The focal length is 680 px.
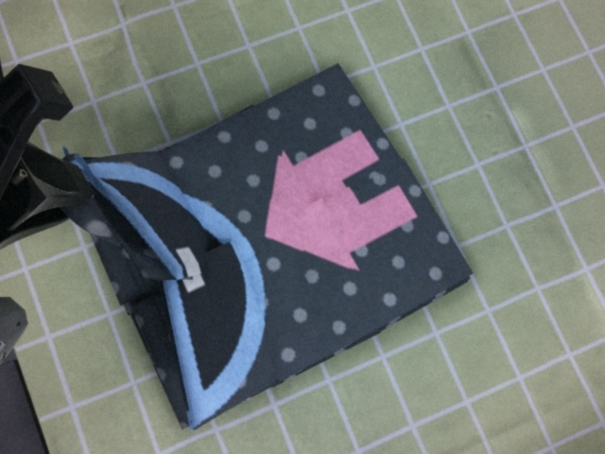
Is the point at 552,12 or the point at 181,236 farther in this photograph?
the point at 552,12

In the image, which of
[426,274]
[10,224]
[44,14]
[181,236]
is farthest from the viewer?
[44,14]

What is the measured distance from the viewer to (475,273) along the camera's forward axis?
0.46 meters

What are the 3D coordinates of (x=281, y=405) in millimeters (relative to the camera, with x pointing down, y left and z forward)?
(114, 14, 434)

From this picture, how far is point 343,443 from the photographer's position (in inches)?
17.03

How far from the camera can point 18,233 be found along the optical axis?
33.4cm

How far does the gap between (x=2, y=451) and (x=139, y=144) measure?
22.0 cm

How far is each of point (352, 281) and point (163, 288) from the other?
0.12 meters

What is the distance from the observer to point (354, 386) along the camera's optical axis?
441mm

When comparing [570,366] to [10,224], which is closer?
[10,224]

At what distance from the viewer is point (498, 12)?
0.51m

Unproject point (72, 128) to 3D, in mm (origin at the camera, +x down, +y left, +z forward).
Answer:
(-68, 158, 465)

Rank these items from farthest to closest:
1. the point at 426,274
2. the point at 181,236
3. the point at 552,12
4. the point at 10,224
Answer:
the point at 552,12 → the point at 426,274 → the point at 181,236 → the point at 10,224

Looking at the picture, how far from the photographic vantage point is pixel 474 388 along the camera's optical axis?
446 millimetres

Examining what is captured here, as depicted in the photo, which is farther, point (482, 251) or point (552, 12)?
point (552, 12)

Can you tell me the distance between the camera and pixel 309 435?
0.43m

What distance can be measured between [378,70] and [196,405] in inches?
10.43

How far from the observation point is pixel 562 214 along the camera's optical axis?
1.566 feet

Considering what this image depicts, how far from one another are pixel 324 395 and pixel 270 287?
3.15 inches

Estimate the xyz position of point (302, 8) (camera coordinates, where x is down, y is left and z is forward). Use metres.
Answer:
(-0.159, 0.000, 0.498)

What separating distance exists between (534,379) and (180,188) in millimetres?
263

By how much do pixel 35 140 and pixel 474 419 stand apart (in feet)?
1.14

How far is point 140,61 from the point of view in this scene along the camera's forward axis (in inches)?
18.83
